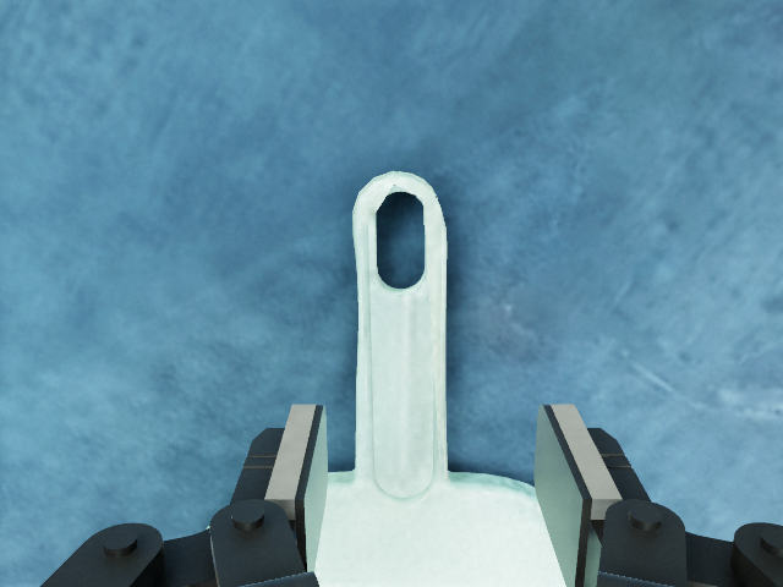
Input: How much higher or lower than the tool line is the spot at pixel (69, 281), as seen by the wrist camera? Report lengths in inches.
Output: up 1.1 in
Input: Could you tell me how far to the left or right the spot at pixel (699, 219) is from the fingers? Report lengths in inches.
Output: right 2.5 in
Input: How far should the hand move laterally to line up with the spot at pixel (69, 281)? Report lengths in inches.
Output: left 3.3 in
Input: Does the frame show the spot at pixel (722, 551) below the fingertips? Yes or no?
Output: yes
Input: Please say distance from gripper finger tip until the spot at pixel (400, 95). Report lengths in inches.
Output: approx. 3.1 in
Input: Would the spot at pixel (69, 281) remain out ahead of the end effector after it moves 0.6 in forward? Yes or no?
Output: yes
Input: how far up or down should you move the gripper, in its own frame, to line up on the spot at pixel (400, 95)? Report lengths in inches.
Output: up 2.8 in
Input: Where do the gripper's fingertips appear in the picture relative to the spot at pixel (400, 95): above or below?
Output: below
